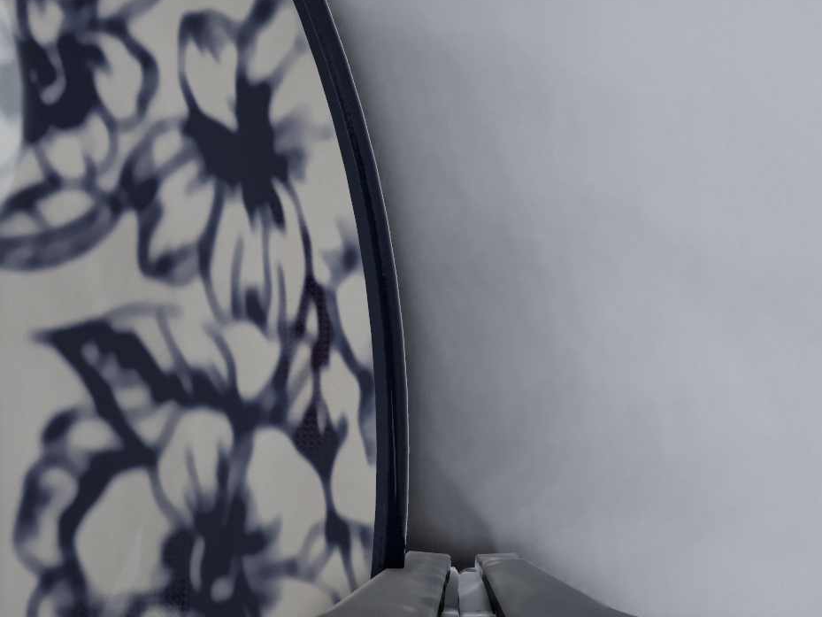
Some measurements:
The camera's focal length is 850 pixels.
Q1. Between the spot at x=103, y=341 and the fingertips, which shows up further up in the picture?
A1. the spot at x=103, y=341

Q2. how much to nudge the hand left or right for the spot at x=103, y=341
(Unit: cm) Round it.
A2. left: 4 centimeters

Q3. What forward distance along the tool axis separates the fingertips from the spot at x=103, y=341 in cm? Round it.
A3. 1 centimeter

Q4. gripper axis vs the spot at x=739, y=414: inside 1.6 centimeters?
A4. no

